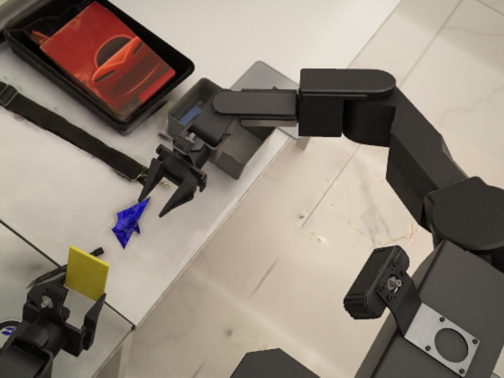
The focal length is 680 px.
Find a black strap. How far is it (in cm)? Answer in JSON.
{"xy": [32, 113], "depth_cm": 142.4}
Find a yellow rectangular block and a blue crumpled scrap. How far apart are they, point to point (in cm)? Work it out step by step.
Yellow rectangular block: at (79, 276), depth ≈ 108.9 cm
Blue crumpled scrap: at (122, 226), depth ≈ 131.6 cm
Gap across the image ≈ 6.8 cm
Depth gap = 131.6 - 108.9 = 22.7 cm
Distance = sqrt(gap across the image^2 + depth gap^2) = sqrt(6.8^2 + 22.7^2) = 23.7 cm
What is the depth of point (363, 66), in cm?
269.7
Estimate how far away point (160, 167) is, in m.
1.189
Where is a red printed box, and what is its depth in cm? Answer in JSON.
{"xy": [85, 50], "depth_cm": 147.8}
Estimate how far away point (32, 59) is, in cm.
143.9
